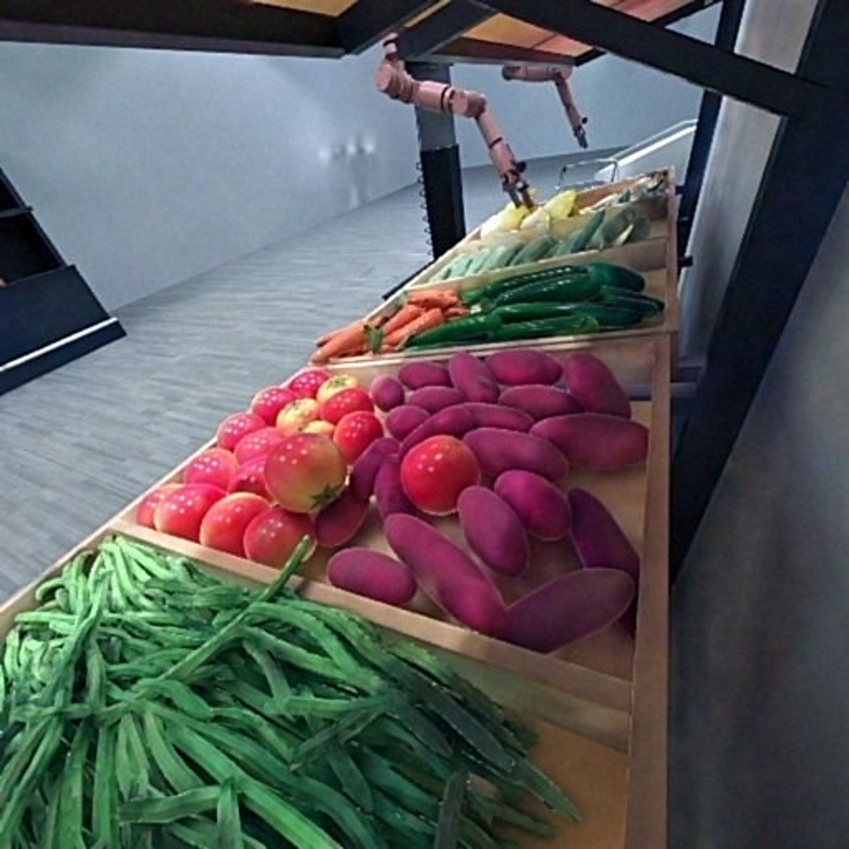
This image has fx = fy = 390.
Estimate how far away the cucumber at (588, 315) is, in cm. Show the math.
Physical span ≈ 22.6 cm
Edge pixels: (494, 310), (643, 318)
Apparent span = √((643 - 494)² + (318 - 310)²) = 149 px
Distance = focal length · physical span / apparent span = 390 · 22.6 / 149 = 59.2 cm
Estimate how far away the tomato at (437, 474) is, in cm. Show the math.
Physical span ≈ 7.6 cm
Edge pixels: (413, 503), (464, 444)
Apparent span = √((464 - 413)² + (503 - 444)²) = 78 px
Distance = focal length · physical span / apparent span = 390 · 7.6 / 78 = 38.0 cm
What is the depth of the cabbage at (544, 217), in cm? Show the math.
Physical span ≈ 15.3 cm
Edge pixels: (525, 228), (573, 202)
Apparent span = √((573 - 525)² + (228 - 202)²) = 55 px
Distance = focal length · physical span / apparent span = 390 · 15.3 / 55 = 108.5 cm
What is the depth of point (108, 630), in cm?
34.0
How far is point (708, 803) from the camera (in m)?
0.389
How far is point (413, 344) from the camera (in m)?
0.732
